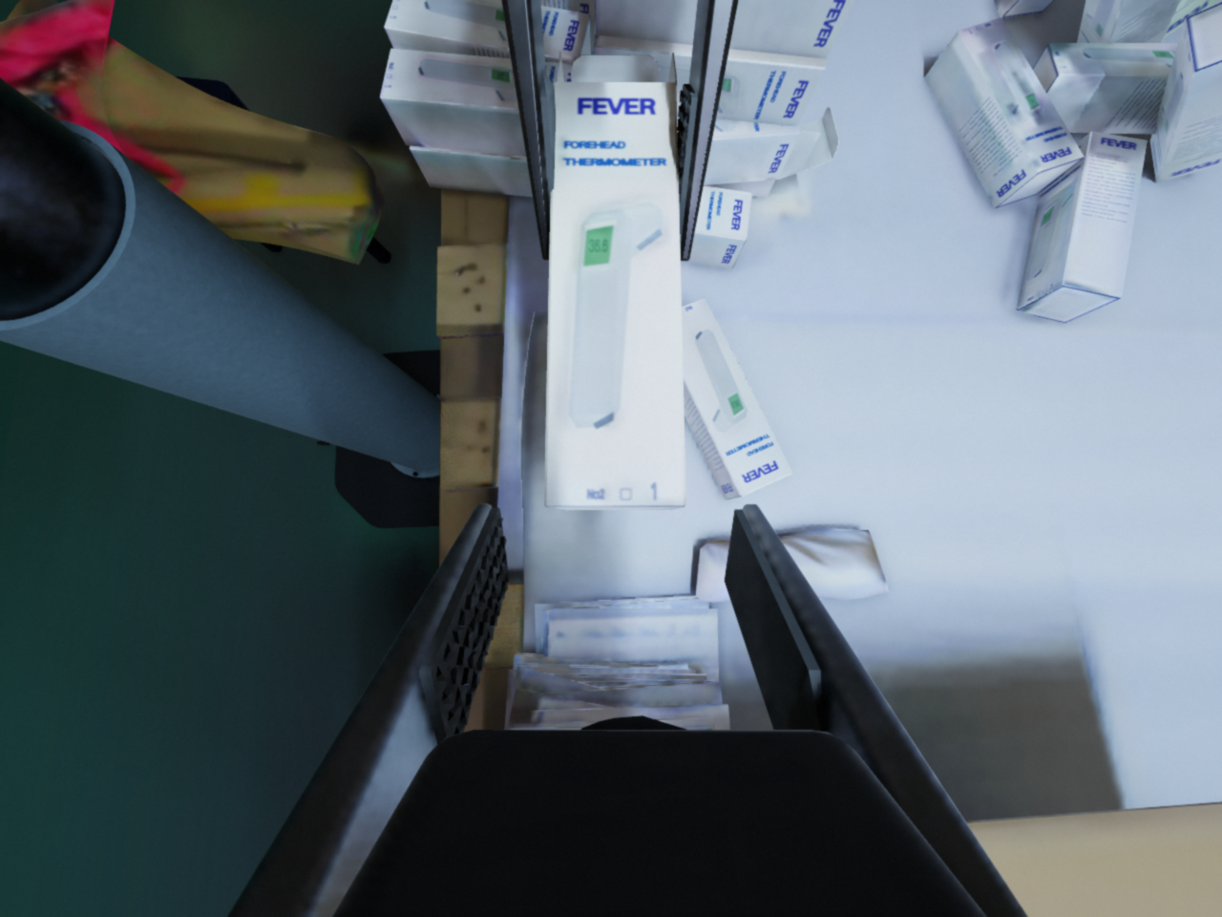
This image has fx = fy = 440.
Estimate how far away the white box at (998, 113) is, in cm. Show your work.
Physical size ≈ 16.1 cm
Opposite edges: (953, 37), (1043, 188)
Apparent size = sqrt((1043 - 953)^2 + (188 - 37)^2) = 176 px
Depth = focal length * physical size / apparent size = 440 * 16.1 / 176 = 40.3 cm
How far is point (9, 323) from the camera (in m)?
0.318
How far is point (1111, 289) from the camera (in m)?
0.360
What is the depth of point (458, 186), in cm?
41.6
